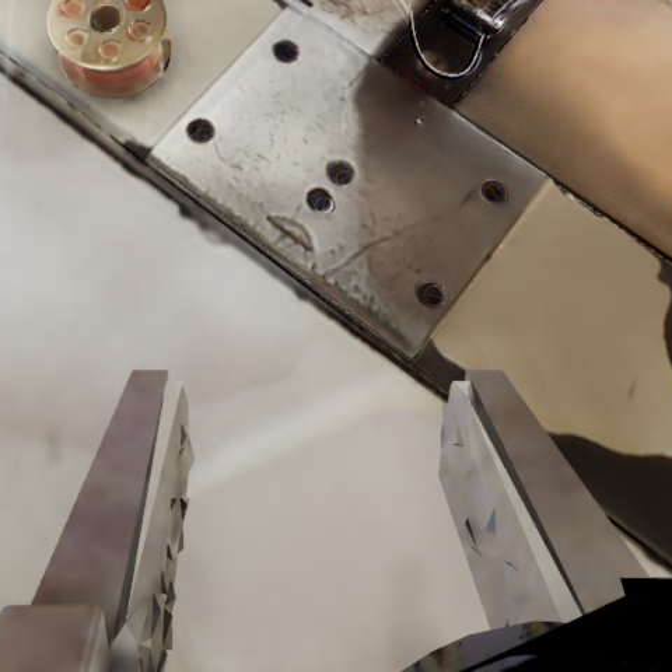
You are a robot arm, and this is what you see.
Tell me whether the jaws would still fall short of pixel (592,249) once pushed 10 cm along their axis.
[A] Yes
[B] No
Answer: [B] No
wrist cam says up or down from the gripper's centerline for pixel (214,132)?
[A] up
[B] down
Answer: [A] up
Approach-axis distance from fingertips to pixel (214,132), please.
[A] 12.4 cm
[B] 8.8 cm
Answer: [B] 8.8 cm
